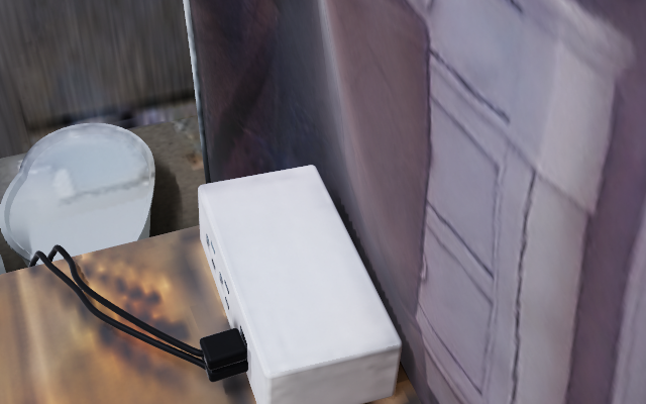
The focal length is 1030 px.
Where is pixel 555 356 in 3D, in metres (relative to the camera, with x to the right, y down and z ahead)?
(0.081, 0.054, 0.359)

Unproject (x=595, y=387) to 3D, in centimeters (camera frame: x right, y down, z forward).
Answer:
(8.8, 6.0, 33.4)

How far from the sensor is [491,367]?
0.420 meters

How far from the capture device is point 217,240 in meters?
0.551

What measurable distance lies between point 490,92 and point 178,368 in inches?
10.43

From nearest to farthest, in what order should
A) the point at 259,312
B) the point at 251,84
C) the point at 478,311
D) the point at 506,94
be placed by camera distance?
the point at 506,94, the point at 478,311, the point at 259,312, the point at 251,84

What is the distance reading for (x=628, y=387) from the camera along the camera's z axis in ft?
1.012

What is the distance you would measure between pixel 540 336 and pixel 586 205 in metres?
0.077

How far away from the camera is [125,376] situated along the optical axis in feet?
1.779

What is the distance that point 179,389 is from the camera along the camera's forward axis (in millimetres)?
537

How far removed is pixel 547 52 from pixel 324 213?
268 mm

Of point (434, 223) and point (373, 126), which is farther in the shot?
point (373, 126)

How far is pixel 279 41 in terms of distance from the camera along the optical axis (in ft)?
2.099

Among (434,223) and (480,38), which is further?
(434,223)

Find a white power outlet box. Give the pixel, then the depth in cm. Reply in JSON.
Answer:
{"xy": [306, 250], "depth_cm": 54.7}

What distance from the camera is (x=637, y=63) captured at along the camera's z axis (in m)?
0.259

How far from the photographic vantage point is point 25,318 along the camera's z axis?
570mm

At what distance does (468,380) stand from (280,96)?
0.277 m
